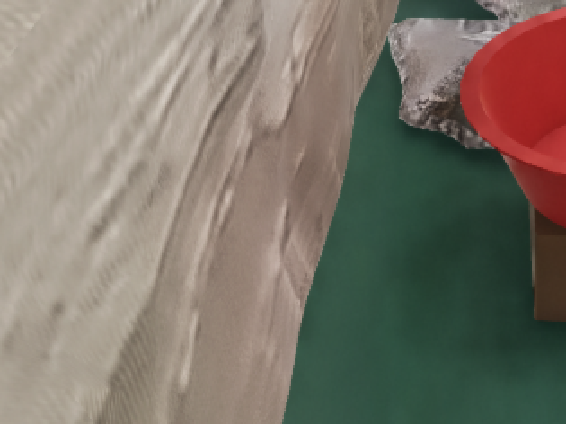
1. how far away is the spot at (291, 79) from the camera in this shot
around 40.8 centimetres
2. Is the spot at (110, 299) at less than 50 centimetres from the camera? Write 1 for yes and 0 for no.
1
3. What's the camera's distance to the spot at (189, 308)?
around 31.6 centimetres
